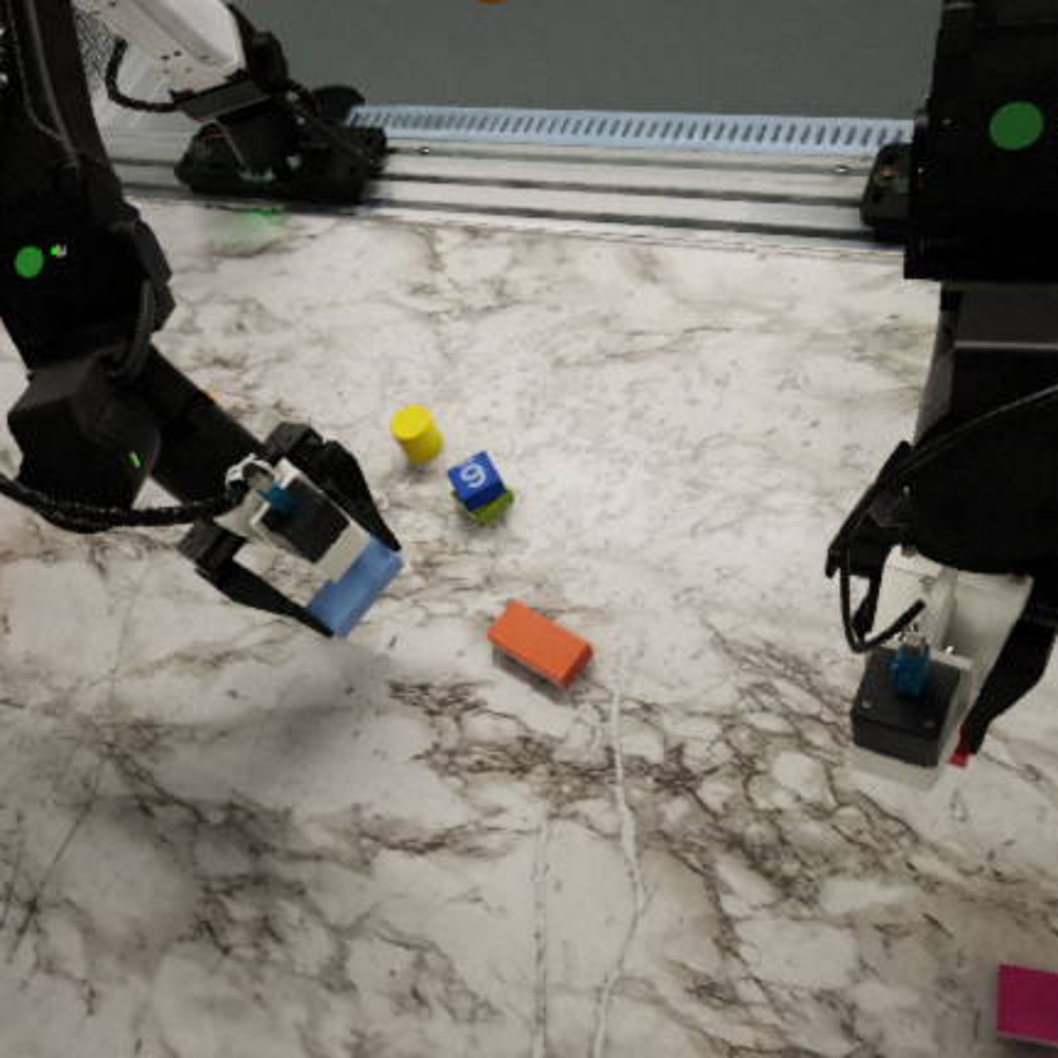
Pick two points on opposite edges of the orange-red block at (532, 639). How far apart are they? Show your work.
True span ≈ 6.1 cm
Edges: (499, 619), (582, 670)
Span in pixels = √((582 - 499)² + (670 - 619)²) = 97 px
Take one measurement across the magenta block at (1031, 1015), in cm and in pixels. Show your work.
True span ≈ 3.2 cm
Edges: (1027, 1040), (1039, 970)
Span in pixels = √((1039 - 1027)² + (1040 - 970)²) = 71 px
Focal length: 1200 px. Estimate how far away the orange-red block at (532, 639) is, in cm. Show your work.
Distance = focal length · true span / span in pixels = 1200 · 6.1 / 97 = 75.5 cm
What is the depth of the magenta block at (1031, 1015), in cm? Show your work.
Distance = focal length · true span / span in pixels = 1200 · 3.2 / 71 = 54.1 cm
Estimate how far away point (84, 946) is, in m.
0.744
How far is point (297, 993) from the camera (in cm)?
68.5
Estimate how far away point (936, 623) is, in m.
0.427
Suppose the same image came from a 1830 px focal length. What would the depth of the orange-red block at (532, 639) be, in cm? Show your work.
Distance = focal length · true span / span in pixels = 1830 · 6.1 / 97 = 115.1 cm
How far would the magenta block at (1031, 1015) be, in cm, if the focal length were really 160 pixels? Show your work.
Distance = focal length · true span / span in pixels = 160 · 3.2 / 71 = 7.2 cm
